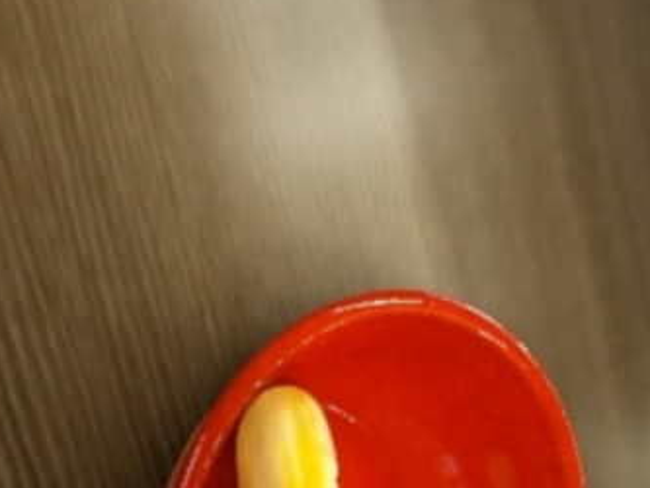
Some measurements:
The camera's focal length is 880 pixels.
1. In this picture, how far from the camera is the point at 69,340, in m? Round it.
0.25
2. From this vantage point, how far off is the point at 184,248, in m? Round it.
0.27
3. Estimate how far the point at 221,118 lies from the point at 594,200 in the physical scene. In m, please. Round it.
0.18
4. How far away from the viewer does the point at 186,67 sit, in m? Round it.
0.28
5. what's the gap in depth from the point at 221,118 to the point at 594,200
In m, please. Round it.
0.11
